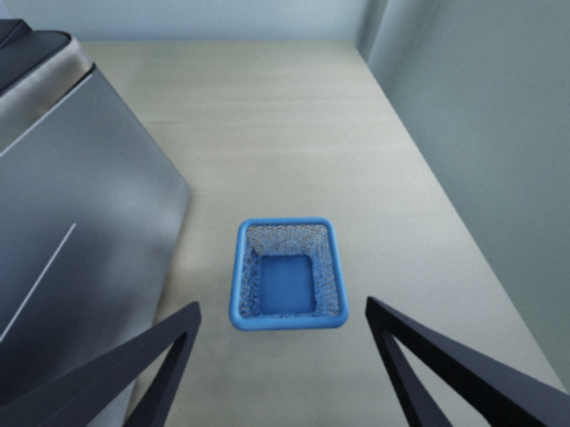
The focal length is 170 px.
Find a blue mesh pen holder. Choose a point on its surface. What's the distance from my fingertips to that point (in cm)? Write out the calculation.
Where the fingertips would meet: at (283, 308), depth ≈ 10.3 cm
Blue mesh pen holder: at (286, 306), depth ≈ 19.4 cm
Forward = object depth - fingertip depth = 19.4 - 10.3 = 9.1 cm
Right of the fingertips ≈ 0.3 cm
Down from the fingertips ≈ 4.9 cm
Straight-line distance = √(forward² + right² + down²) = √(9.1² + 0.3² + 4.9²) = 10.3 cm
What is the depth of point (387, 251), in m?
0.230
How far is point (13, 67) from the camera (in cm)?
10.1
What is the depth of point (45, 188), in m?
0.102
